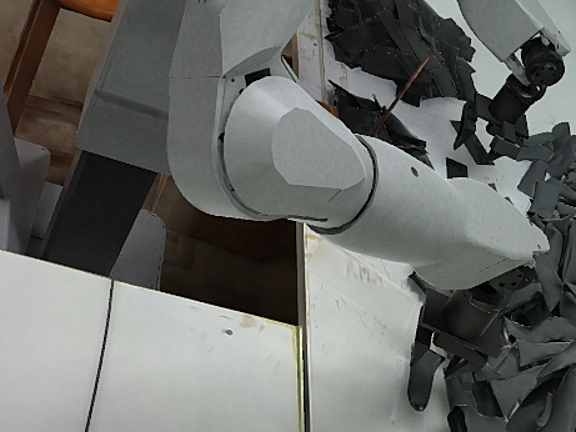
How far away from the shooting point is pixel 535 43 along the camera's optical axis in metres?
1.363

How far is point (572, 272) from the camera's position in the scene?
4.200ft

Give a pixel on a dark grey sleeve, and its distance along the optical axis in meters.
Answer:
(416, 378), 1.152 meters

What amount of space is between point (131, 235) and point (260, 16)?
123.2 cm

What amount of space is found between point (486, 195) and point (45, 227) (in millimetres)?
1080

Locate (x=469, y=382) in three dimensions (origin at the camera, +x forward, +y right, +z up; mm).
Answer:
(1159, 244, -224)

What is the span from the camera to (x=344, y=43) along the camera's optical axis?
1.632 meters

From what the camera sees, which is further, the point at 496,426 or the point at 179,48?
the point at 496,426

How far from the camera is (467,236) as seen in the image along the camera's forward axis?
841 mm

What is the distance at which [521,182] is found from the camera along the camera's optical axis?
1.612m

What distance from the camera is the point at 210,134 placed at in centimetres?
62.4

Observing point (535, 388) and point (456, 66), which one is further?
point (456, 66)

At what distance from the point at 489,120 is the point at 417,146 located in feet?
0.421

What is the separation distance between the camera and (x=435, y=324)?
3.427 ft

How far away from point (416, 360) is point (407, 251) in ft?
1.110

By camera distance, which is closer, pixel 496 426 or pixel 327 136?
pixel 327 136

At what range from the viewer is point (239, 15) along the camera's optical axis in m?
0.623

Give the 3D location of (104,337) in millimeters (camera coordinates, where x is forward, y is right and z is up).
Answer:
(998, -211, -140)
